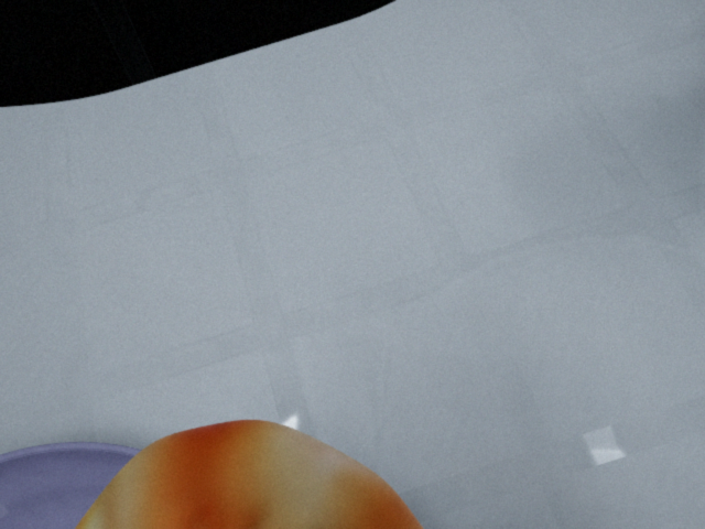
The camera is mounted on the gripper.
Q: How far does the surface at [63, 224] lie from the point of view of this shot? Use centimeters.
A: about 31.2 centimeters
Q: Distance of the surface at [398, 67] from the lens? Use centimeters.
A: about 34.3 centimeters
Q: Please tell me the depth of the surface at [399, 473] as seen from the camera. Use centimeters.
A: about 24.1 centimeters
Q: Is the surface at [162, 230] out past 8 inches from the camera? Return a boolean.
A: true
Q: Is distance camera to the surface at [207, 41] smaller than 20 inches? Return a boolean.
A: false
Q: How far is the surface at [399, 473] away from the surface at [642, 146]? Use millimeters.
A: about 195 millimeters
